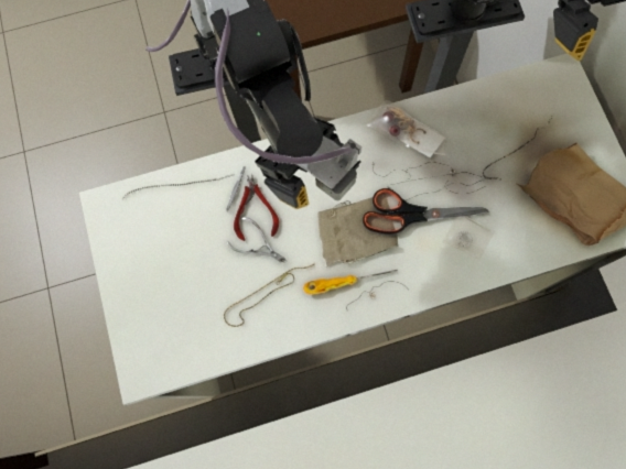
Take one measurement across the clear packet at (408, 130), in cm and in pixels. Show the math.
Actual span ≈ 14.2 cm
Edges: (375, 111), (444, 150)
Apparent span = sqrt((444 - 375)^2 + (150 - 111)^2) = 79 px
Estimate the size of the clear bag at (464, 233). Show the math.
Actual span ≈ 6.7 cm
Edges: (451, 227), (486, 245)
Apparent span = sqrt((486 - 451)^2 + (245 - 227)^2) = 39 px
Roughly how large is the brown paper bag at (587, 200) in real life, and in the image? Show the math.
Actual span ≈ 17.6 cm
Edges: (540, 159), (619, 228)
Apparent span = sqrt((619 - 540)^2 + (228 - 159)^2) = 105 px
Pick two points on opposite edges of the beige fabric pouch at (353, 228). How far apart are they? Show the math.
Actual span ≈ 10.7 cm
Edges: (344, 201), (363, 258)
Apparent span = sqrt((363 - 344)^2 + (258 - 201)^2) = 60 px
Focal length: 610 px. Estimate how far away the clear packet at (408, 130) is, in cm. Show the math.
Depth = focal length * actual span / apparent span = 610 * 14.2 / 79 = 109.6 cm
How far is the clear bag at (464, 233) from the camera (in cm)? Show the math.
Depth = focal length * actual span / apparent span = 610 * 6.7 / 39 = 104.8 cm
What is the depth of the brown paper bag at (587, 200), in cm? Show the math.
Depth = focal length * actual span / apparent span = 610 * 17.6 / 105 = 102.2 cm
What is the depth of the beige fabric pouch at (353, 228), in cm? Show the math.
Depth = focal length * actual span / apparent span = 610 * 10.7 / 60 = 108.8 cm
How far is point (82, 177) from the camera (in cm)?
187.4
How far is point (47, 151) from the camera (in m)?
1.901
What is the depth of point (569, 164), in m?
1.037
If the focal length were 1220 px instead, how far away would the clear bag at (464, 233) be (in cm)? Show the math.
Depth = focal length * actual span / apparent span = 1220 * 6.7 / 39 = 209.6 cm
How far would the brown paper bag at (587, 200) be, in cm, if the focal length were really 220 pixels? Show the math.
Depth = focal length * actual span / apparent span = 220 * 17.6 / 105 = 36.9 cm
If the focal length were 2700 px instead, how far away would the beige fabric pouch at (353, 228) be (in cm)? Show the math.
Depth = focal length * actual span / apparent span = 2700 * 10.7 / 60 = 481.5 cm
